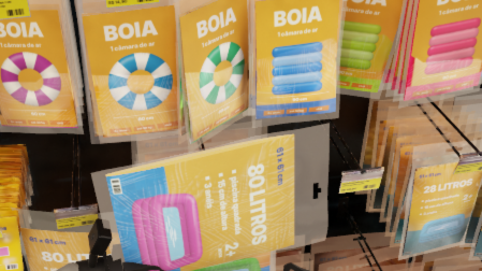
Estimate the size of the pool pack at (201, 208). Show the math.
True size ≈ 34.7 cm
Edges: (110, 229), (328, 180)
Size in the image = √((328 − 110)² + (229 − 180)²) = 223 px
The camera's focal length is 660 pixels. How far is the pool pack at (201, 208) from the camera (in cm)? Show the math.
Depth = focal length × true size ÷ size in the image = 660 × 34.7 ÷ 223 = 102.7 cm
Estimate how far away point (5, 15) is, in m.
0.959
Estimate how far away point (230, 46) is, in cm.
112.3
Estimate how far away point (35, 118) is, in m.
1.220
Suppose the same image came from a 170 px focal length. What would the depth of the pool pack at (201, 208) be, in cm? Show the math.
Depth = focal length × true size ÷ size in the image = 170 × 34.7 ÷ 223 = 26.5 cm
